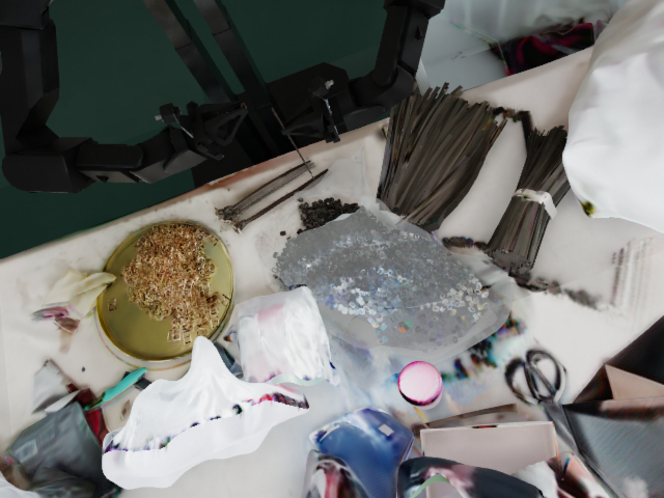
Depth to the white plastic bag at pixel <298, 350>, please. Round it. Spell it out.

one hundred twenty-nine centimetres

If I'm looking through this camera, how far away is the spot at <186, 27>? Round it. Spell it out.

one hundred forty-eight centimetres

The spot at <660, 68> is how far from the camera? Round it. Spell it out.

one hundred twenty-four centimetres

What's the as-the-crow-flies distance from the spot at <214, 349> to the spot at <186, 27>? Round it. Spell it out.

seventy-six centimetres

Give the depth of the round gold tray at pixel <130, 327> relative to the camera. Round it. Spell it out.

one hundred forty-eight centimetres

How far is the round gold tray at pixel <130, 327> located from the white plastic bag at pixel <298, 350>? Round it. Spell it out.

forty-four centimetres

